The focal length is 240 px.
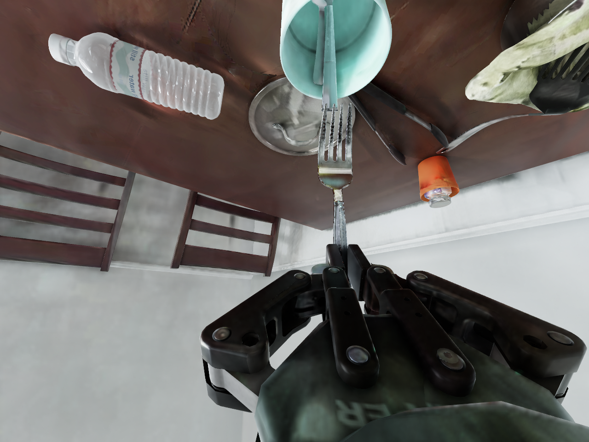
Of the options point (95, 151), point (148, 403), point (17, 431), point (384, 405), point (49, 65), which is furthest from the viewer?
point (148, 403)

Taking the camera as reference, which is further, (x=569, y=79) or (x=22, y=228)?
(x=22, y=228)

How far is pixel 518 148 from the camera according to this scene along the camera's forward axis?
20.44 inches

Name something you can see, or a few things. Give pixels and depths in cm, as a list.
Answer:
- silver fork (332, 176): 18.4 cm
- clear water bottle (123, 74): 29.5 cm
- orange cup (442, 177): 51.5 cm
- chair (57, 253): 85.1 cm

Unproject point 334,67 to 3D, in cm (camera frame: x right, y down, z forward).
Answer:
(3.7, -14.2, 22.1)

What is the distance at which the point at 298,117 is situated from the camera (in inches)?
16.48

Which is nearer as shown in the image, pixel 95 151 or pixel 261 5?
pixel 261 5

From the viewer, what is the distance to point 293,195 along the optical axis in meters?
0.735

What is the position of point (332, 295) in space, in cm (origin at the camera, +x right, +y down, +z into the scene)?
(1.5, 3.0, 9.6)

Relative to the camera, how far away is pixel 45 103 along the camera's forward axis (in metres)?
0.407

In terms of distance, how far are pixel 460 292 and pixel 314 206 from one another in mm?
707

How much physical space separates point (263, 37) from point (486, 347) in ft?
1.236

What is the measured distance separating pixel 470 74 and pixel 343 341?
0.455m

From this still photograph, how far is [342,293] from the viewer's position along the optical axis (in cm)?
9.7

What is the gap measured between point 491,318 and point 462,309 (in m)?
0.010

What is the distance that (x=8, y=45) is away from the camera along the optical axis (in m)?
0.317

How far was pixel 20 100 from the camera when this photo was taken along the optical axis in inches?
15.81

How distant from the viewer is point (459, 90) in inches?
15.04
